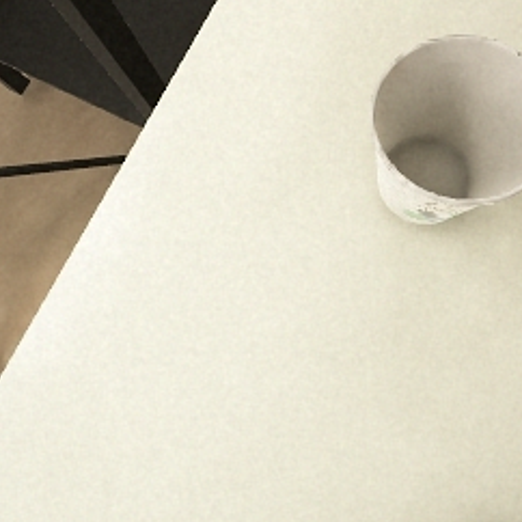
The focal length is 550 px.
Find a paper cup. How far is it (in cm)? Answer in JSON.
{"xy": [486, 126], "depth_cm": 31.2}
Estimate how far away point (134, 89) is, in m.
0.78
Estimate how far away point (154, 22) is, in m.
1.12
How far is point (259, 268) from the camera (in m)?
0.36
